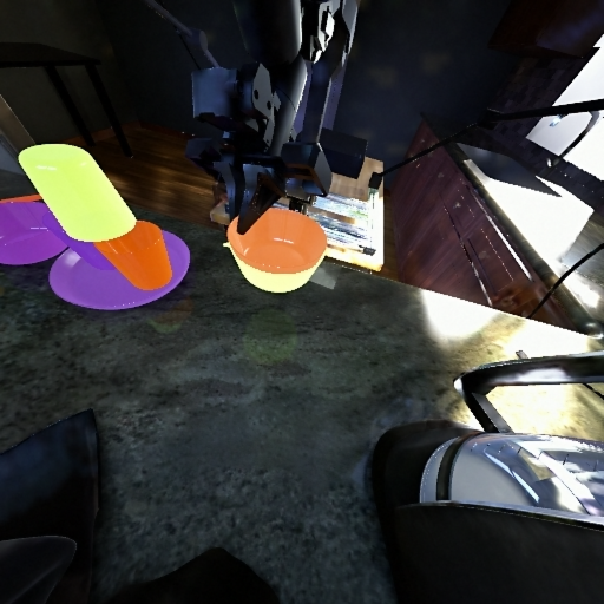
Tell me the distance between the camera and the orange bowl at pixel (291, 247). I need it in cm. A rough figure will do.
31 cm

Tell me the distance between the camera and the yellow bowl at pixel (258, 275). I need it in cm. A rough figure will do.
22 cm

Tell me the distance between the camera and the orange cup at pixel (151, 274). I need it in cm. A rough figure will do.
30 cm

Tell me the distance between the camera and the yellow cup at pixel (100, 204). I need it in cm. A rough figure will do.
24 cm

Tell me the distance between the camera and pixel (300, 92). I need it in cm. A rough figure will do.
24 cm

